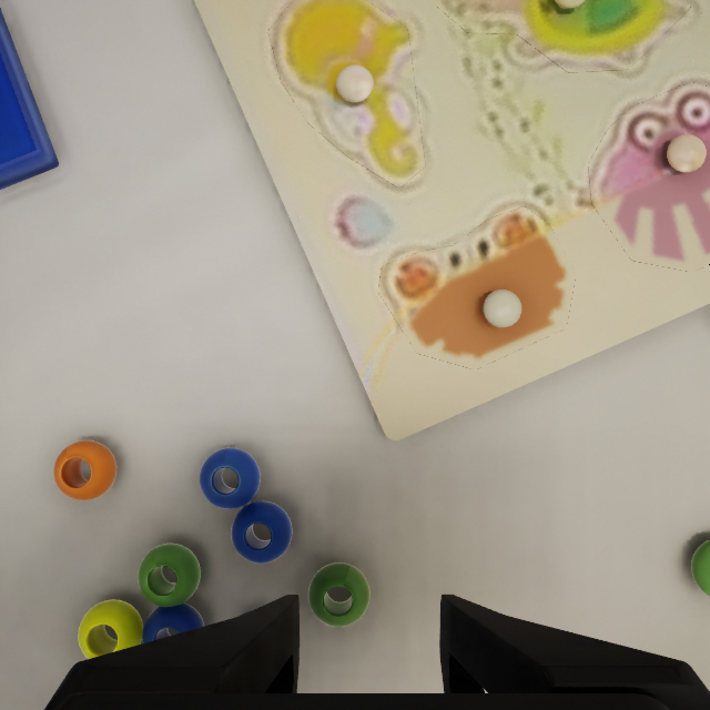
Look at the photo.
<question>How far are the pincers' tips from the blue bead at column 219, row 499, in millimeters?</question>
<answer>79 millimeters</answer>
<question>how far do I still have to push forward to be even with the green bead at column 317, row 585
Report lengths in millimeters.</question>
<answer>59 millimeters</answer>
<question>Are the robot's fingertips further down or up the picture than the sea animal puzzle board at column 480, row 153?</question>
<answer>Down</answer>
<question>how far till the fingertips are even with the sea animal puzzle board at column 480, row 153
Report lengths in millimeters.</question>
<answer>97 millimeters</answer>
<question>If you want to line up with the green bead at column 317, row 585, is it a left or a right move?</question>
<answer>Left</answer>
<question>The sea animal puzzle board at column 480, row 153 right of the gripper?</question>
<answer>Yes</answer>
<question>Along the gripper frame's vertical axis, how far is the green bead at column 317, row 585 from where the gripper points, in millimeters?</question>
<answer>21 millimeters down</answer>
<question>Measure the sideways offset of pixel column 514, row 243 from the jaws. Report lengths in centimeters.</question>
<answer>4.8 centimeters to the right</answer>
